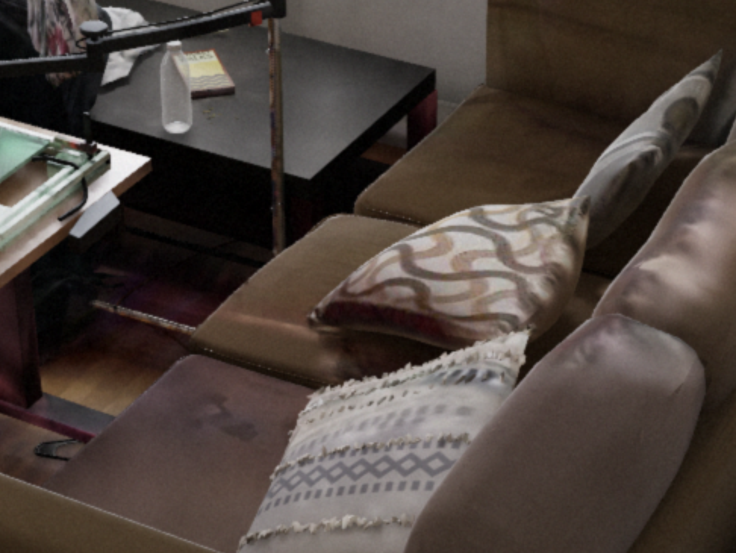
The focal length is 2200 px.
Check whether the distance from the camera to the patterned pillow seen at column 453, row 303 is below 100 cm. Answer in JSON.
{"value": false}
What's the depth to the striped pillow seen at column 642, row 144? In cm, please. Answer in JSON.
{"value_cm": 397}
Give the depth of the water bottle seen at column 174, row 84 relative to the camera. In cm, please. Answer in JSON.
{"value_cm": 449}
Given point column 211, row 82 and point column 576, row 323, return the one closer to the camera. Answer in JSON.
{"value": "point column 576, row 323"}
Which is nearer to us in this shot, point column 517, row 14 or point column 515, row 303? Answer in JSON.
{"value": "point column 515, row 303"}
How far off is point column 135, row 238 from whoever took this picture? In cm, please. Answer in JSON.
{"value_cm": 508}
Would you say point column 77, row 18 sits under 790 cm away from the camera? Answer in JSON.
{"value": true}
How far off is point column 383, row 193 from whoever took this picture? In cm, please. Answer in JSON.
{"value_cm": 434}
